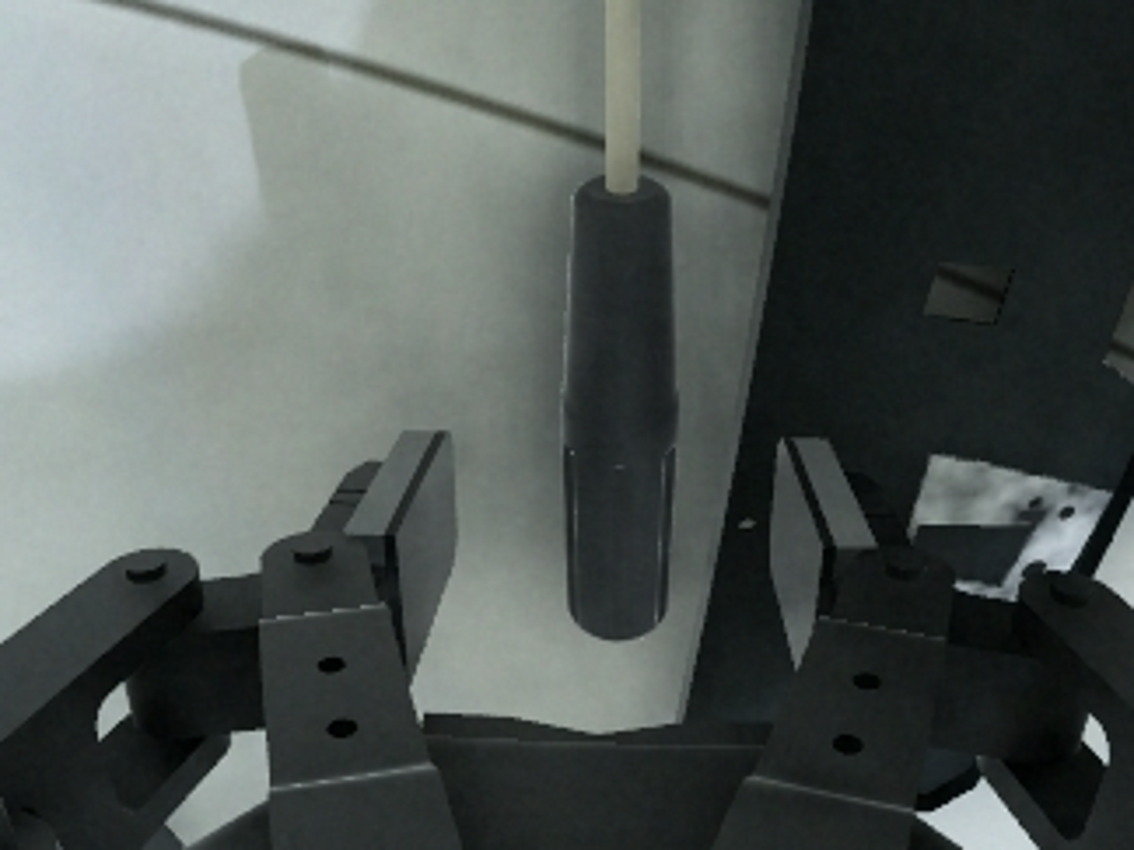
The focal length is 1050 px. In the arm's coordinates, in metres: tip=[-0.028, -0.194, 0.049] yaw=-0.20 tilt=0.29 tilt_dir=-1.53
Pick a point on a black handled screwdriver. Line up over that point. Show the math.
Black handled screwdriver: at (603, 585)
Spot straight below the gripper: (611, 490)
Error right in the image ≈ -0.001 m
Error up in the image ≈ -0.021 m
Image right, in the arm's axes = (cos(yaw), sin(yaw)) = (cos(-0.20), sin(-0.20)) = (0.980, -0.199)
Image up, in the arm's axes = (-sin(yaw), cos(yaw)) = (0.199, 0.980)
Move = error right × image right + error up × image up = -0.001 × (0.980, -0.199) + (-0.021) × (0.199, 0.980) = (-0.005, -0.020) m
New position = tip + move = (-0.028, -0.194) + (-0.005, -0.020) = (-0.033, -0.214) m
Length of the move = √((-0.005)² + (-0.020)²) = 0.021 m
Lined up before moving (within 0.02 m)? 0.021 ≥ 0.02, so no
